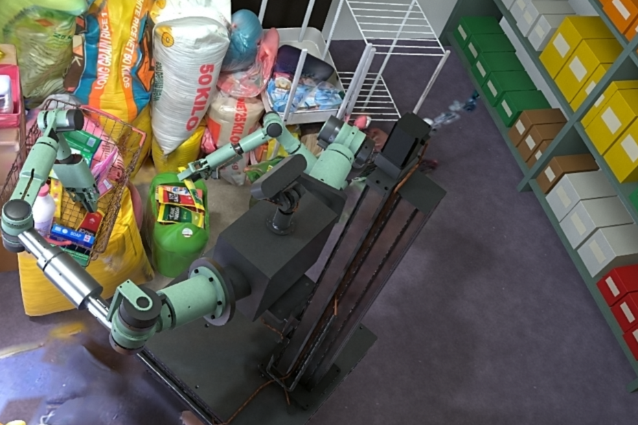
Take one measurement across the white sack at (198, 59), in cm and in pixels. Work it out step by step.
Physical size: about 23.6 cm
Edges: (153, 59), (223, 59)
Size in pixels = 223 - 153 = 70 px
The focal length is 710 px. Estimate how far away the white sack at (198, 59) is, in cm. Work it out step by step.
Distance = focal length * physical size / size in pixels = 710 * 23.6 / 70 = 239.4 cm
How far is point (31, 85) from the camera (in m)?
2.301
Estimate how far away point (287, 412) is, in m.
2.008
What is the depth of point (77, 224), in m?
2.154
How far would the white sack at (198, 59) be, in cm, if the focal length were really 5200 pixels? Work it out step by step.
Distance = focal length * physical size / size in pixels = 5200 * 23.6 / 70 = 1753.1 cm
